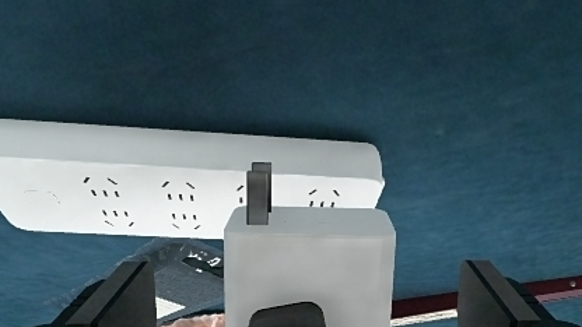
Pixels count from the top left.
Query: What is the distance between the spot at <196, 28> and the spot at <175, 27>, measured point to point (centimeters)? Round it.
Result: 1 centimeter
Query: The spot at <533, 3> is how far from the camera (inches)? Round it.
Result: 9 inches
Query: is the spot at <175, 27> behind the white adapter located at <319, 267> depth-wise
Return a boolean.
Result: true
